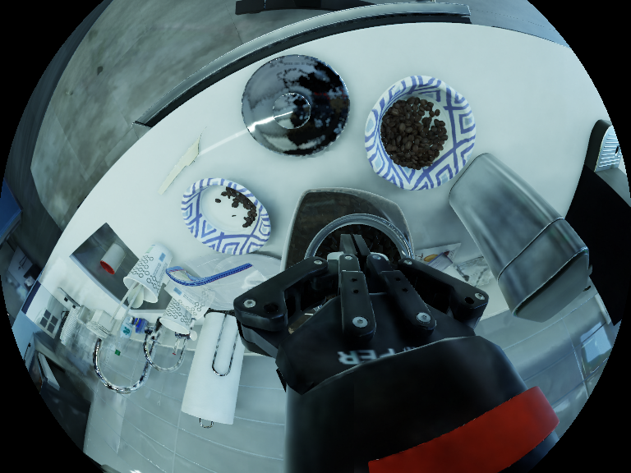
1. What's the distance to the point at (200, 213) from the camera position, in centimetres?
33.7
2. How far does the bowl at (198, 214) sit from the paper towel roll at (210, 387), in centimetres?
38.7
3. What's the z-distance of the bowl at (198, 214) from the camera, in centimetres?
33.2
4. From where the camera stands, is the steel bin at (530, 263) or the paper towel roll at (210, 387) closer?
steel bin
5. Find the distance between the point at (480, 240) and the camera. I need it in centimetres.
23.2
